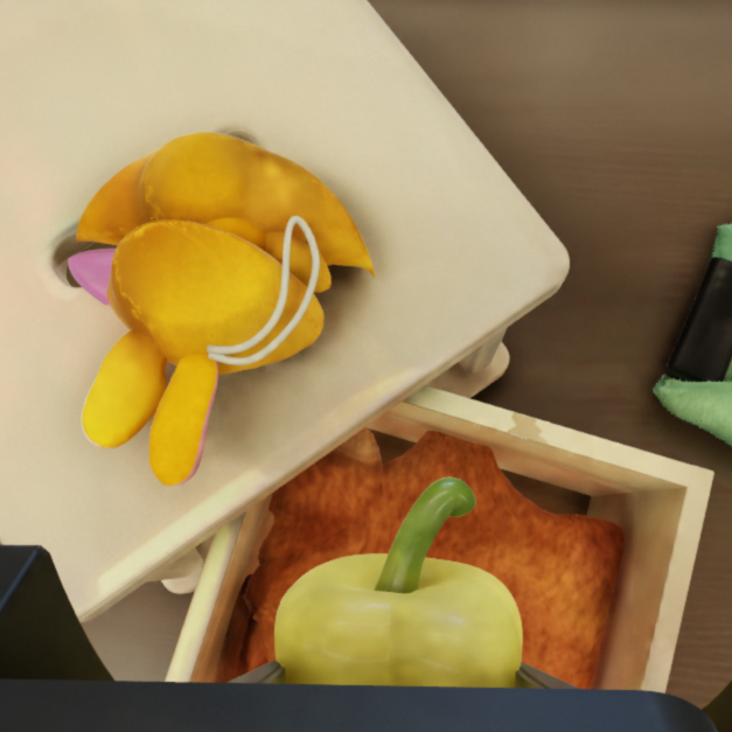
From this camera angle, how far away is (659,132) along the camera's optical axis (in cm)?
32.3

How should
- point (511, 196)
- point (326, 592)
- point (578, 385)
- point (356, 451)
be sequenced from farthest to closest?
point (578, 385), point (356, 451), point (511, 196), point (326, 592)

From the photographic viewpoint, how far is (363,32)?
20.9 centimetres

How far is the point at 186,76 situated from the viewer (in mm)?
208

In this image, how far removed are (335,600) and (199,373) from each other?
0.054 m

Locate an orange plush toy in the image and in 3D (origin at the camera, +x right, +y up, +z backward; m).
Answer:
[214, 274], at (-0.031, 0.018, -0.164)

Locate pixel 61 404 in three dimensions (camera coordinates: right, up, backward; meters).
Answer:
(-0.072, -0.009, -0.191)

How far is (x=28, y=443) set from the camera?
0.619ft

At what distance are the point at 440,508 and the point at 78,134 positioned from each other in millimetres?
133

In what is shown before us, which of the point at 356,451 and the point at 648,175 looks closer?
the point at 356,451

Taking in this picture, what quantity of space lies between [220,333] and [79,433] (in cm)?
5.1

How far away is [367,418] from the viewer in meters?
0.188

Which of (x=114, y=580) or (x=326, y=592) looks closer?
(x=326, y=592)

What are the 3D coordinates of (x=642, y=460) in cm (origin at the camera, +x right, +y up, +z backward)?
(6.8, -2.3, -19.9)

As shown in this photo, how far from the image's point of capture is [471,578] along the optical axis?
155 millimetres

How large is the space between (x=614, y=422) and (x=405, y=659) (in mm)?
185

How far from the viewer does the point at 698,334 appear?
0.291 metres

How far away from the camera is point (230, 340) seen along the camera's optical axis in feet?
0.540
